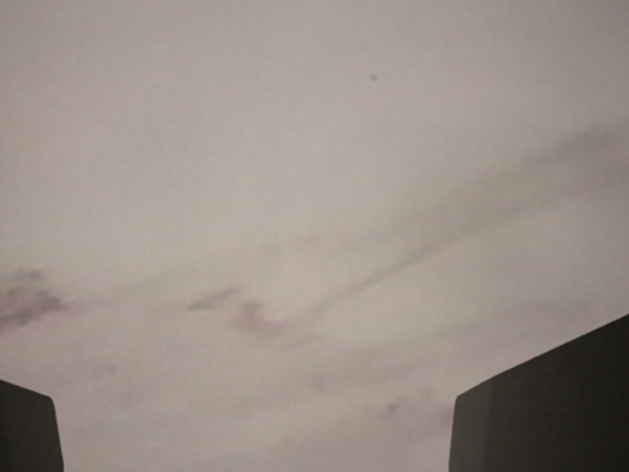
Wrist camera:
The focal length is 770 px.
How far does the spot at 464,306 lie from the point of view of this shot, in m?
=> 0.340
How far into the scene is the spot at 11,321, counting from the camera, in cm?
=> 33.5
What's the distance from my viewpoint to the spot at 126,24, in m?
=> 0.409
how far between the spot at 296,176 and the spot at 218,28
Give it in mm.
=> 100
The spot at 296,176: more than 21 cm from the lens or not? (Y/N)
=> Y.
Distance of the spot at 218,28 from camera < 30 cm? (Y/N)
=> N.
